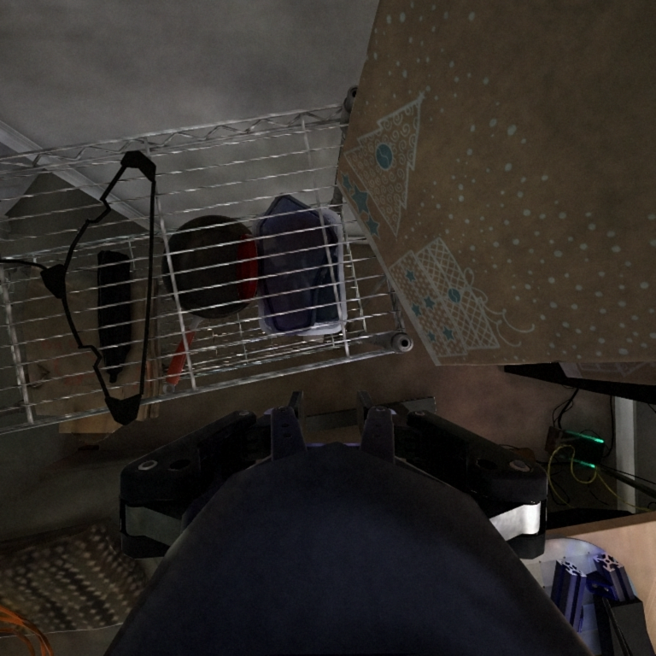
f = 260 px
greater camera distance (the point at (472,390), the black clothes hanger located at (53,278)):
The point at (472,390)
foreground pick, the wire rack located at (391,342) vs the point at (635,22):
The point at (635,22)
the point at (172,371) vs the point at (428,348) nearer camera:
The point at (428,348)
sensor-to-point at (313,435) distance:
138.3 cm
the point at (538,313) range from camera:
21.0 cm
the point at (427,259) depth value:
28.9 cm
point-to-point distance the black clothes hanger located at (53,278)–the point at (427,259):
50.9 cm
